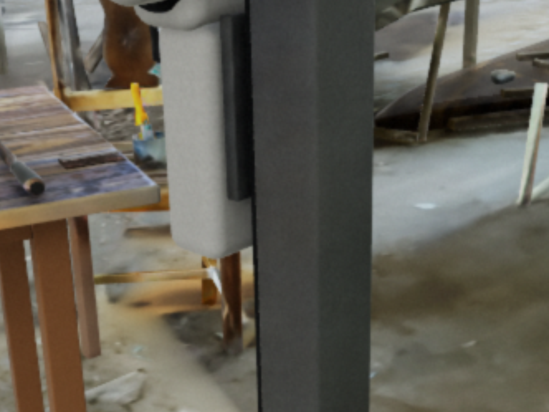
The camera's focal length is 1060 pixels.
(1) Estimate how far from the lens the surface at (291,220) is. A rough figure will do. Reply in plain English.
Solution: Its depth is about 1.2 metres.
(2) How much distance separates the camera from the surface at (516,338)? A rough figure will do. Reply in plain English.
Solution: It's roughly 2.6 metres from the lens.
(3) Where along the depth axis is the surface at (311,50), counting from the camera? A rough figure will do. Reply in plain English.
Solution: I'd say 1.1 metres.
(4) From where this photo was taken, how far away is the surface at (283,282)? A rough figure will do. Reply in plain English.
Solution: About 1.3 metres from the camera.
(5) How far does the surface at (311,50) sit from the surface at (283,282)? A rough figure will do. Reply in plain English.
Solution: 0.3 metres
